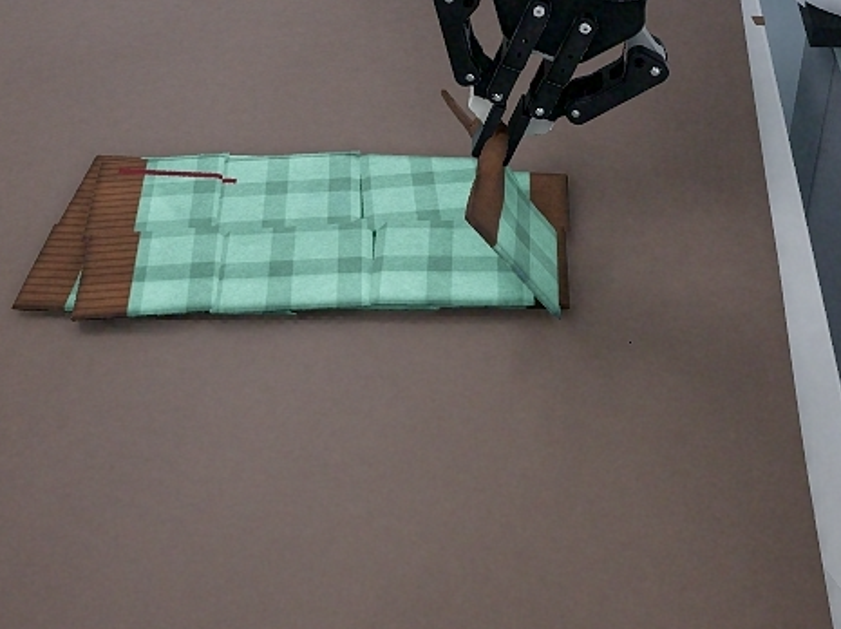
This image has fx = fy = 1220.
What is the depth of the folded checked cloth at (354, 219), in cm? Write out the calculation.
Physical size ≈ 31.6 cm
Edge pixels: (59, 221), (569, 219)
Size in pixels = sqrt((569 - 59)^2 + (221 - 219)^2) = 510 px
Distance from the camera = focal length * physical size / size in pixels = 1220 * 31.6 / 510 = 75.6 cm
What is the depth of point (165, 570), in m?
0.560
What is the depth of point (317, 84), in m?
0.888
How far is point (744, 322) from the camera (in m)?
0.664
